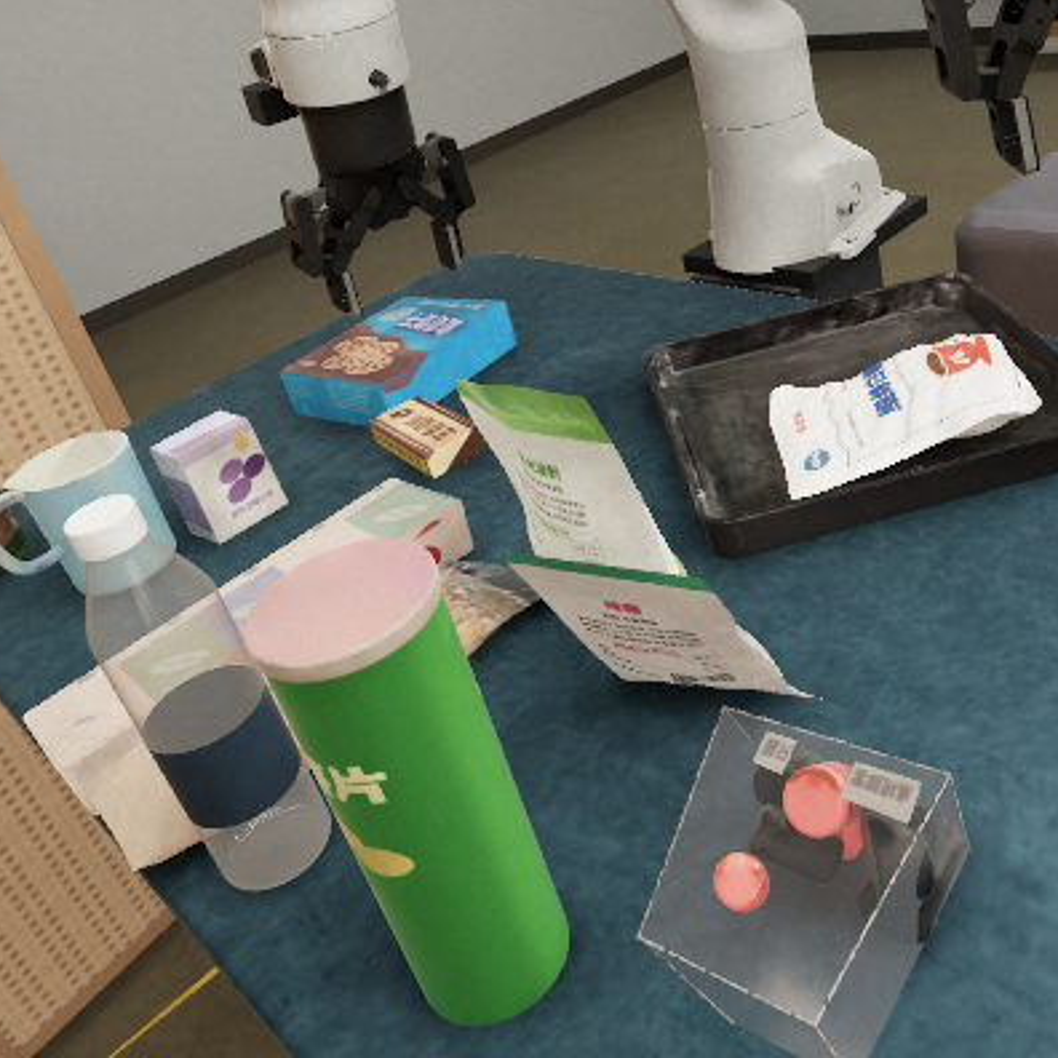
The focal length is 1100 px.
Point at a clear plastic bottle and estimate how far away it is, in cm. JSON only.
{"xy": [247, 789], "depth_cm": 51.9}
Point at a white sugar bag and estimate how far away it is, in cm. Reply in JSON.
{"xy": [816, 460], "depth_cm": 76.1}
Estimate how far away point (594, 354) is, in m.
1.030
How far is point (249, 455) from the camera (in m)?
0.869
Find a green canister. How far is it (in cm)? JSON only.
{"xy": [460, 880], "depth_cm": 42.2}
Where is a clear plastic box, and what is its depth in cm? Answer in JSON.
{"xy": [762, 872], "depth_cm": 41.0}
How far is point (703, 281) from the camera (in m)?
1.141
